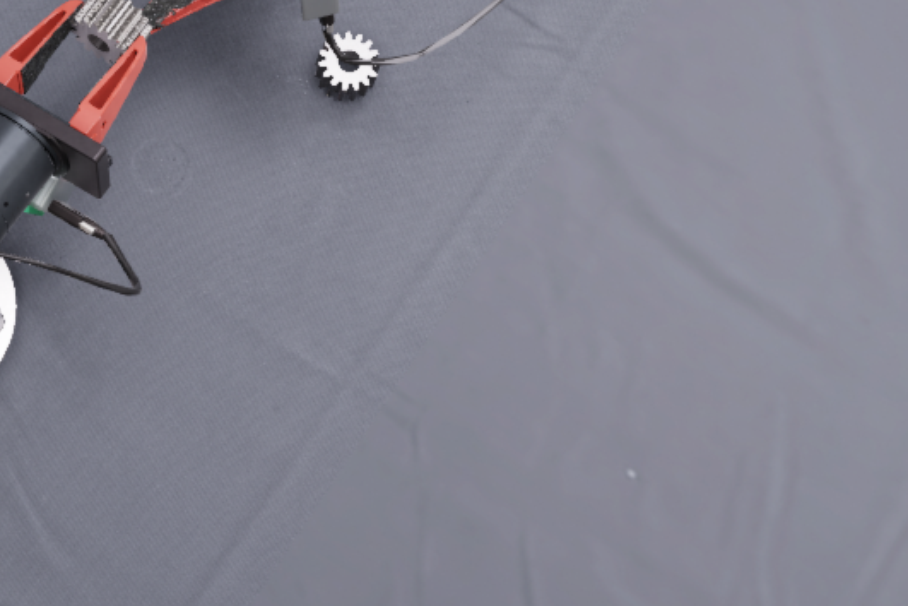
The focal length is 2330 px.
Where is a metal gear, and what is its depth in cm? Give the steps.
Position in the image: (106, 31)
Endpoints: (85, 1), (129, 45)
Size in the image = sqrt((129 - 85)^2 + (45 - 1)^2) = 62 px
Real size ≈ 3.8 cm
Depth = focal length * real size / size in the image = 2330 * 3.8 / 62 = 142.8 cm
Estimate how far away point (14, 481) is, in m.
1.482
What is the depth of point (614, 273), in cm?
158.2
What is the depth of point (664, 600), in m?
1.530
